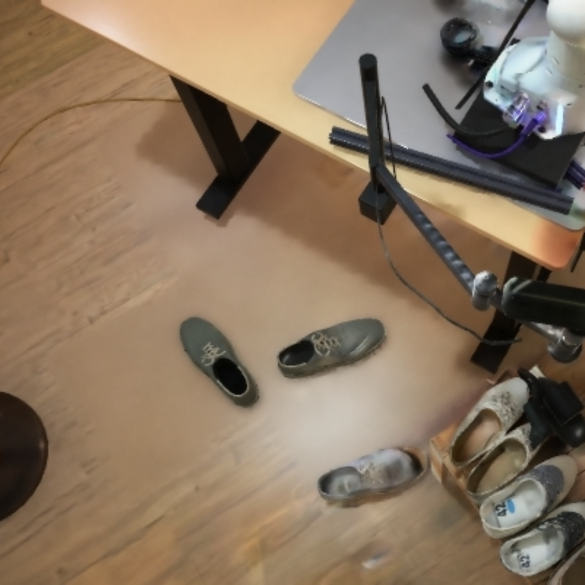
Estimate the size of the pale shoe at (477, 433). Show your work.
True size ≈ 22.5 cm
Edge pixels: (453, 464), (522, 380)
Size in the image = √((522 − 453)² + (464 − 380)²) = 109 px
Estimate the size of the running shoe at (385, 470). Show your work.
True size ≈ 28.7 cm
Edge pixels: (319, 493), (426, 457)
Size in the image = √((426 − 319)² + (493 − 457)²) = 113 px
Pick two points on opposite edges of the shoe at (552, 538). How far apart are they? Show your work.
True size ≈ 8.4 cm
Edge pixels: (539, 520), (564, 556)
Size in the image = √((564 − 539)² + (556 − 520)²) = 44 px
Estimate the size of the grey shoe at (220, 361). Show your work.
True size ≈ 30.5 cm
Edge pixels: (182, 323), (258, 399)
Size in the image = √((258 − 182)² + (399 − 323)²) = 107 px
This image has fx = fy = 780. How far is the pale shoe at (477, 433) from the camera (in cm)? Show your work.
Depth = focal length × true size / size in the image = 780 × 22.5 / 109 = 161.0 cm
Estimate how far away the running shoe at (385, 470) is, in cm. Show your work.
Depth = focal length × true size / size in the image = 780 × 28.7 / 113 = 198.1 cm
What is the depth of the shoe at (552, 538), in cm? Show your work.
Depth = focal length × true size / size in the image = 780 × 8.4 / 44 = 148.9 cm
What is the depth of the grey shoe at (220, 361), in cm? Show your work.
Depth = focal length × true size / size in the image = 780 × 30.5 / 107 = 222.3 cm
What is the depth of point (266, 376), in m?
2.128
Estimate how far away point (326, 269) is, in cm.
223.5
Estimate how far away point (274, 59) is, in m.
1.532
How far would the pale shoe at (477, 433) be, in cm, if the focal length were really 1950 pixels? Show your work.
Depth = focal length × true size / size in the image = 1950 × 22.5 / 109 = 402.5 cm
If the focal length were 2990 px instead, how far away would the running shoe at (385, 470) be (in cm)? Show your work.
Depth = focal length × true size / size in the image = 2990 × 28.7 / 113 = 759.4 cm
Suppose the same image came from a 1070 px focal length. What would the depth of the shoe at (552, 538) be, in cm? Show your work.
Depth = focal length × true size / size in the image = 1070 × 8.4 / 44 = 204.3 cm
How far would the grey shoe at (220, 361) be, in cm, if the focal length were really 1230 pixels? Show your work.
Depth = focal length × true size / size in the image = 1230 × 30.5 / 107 = 350.6 cm
